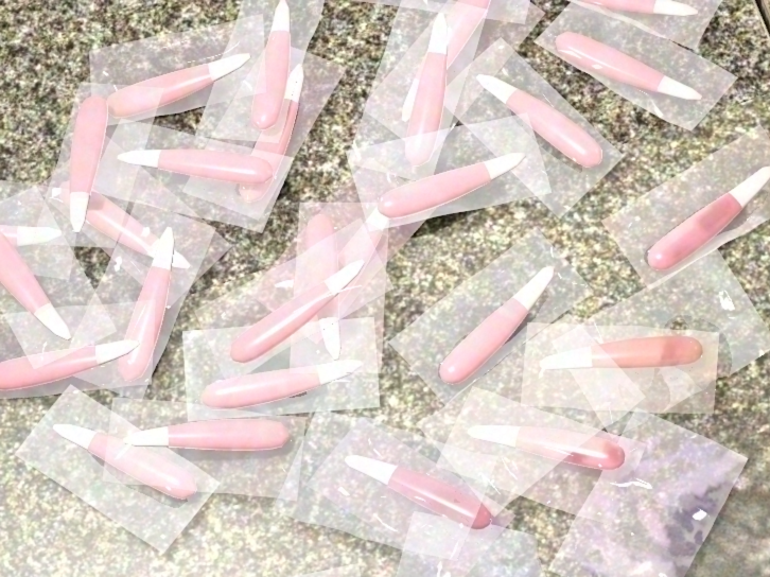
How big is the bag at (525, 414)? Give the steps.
Physical span ~ 11.4 cm
Edges: (455, 469), (601, 356)
Span in pixels = sqrt((601 - 455)**2 + (469 - 356)**2) = 185 px
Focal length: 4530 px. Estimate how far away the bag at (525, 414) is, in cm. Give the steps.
Distance = focal length * physical span / span in pixels = 4530 * 11.4 / 185 = 279.1 cm
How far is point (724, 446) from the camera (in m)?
2.757
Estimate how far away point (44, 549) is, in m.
2.752
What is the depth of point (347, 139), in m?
2.846
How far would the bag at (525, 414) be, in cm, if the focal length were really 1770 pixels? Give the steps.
Distance = focal length * physical span / span in pixels = 1770 * 11.4 / 185 = 109.1 cm
